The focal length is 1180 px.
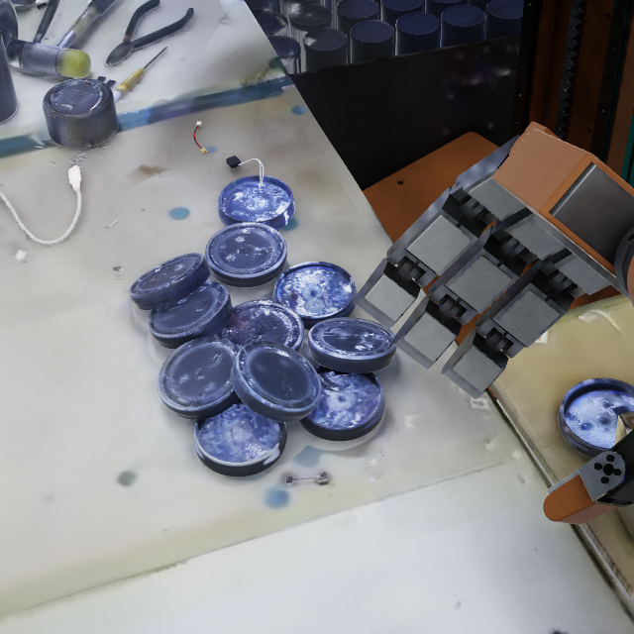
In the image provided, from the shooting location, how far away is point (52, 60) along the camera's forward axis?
1.130 meters

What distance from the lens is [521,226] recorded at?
2.338ft

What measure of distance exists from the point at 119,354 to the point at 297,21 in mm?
934

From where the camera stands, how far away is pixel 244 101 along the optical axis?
3.639 ft

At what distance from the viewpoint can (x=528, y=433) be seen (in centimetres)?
80.7

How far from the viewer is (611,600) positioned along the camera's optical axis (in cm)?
72.1

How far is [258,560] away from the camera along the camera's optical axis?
74.9 centimetres

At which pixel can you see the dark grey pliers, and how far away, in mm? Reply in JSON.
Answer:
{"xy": [117, 56], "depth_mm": 1159}

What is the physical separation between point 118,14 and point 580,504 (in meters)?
0.804

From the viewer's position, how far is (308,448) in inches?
31.97

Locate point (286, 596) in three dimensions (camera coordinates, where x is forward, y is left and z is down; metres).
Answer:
(0.730, 0.019, 0.173)

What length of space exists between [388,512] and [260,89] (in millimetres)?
502

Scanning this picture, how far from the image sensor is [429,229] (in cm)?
73.5

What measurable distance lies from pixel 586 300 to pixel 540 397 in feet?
2.260

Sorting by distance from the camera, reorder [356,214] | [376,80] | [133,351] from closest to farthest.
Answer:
[133,351] → [356,214] → [376,80]

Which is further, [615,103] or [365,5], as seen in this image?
[365,5]

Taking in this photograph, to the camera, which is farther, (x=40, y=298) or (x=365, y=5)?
(x=365, y=5)

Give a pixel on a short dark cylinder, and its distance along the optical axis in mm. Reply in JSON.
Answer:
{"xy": [79, 121], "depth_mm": 1042}

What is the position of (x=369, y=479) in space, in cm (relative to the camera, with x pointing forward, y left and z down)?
(79.1, -3.5, 10.9)
